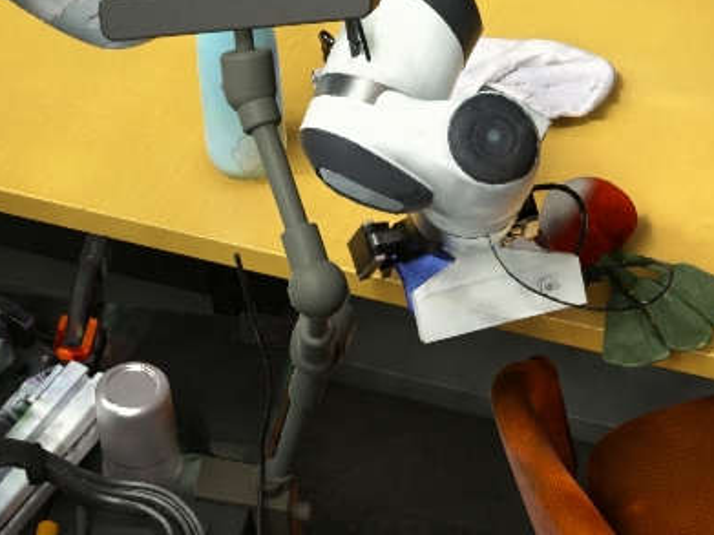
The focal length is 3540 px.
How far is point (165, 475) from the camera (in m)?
2.53
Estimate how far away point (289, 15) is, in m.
2.20
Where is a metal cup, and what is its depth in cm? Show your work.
Pixel: (128, 439)
Edge pixels: (98, 430), (175, 421)
Size in the image = √((175 - 98)² + (430 - 421)²) = 78 px
True size ≈ 5.4 cm
Distance = focal length × true size / size in the image = 3540 × 5.4 / 78 = 245.1 cm
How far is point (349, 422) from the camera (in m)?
3.80
